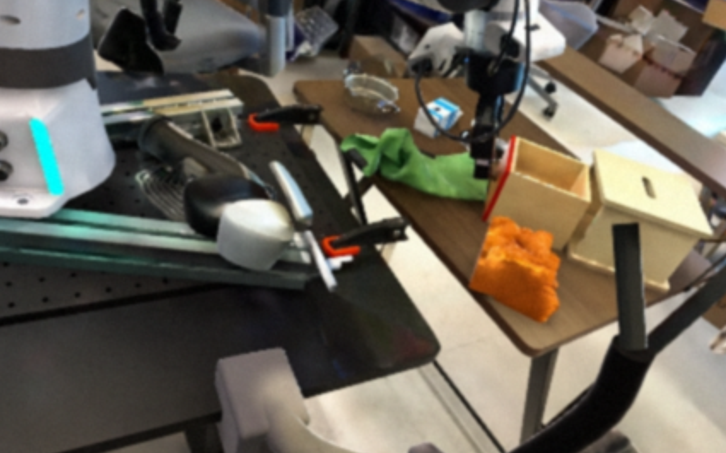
camera-to-green cloth located at (366,149) distance = 885 mm
the silver pot located at (376,96) depth from viewpoint = 1039 mm
the orange-brown block located at (525,289) depth (from camera) = 657 mm
more distant: the point at (229,417) or the point at (468,335) = The point at (468,335)
nearer to lens (the point at (122,111) / the point at (323,262)) = The point at (323,262)
Distance (the green cloth located at (366,149), the orange-brown block located at (525,289)) = 351 mm
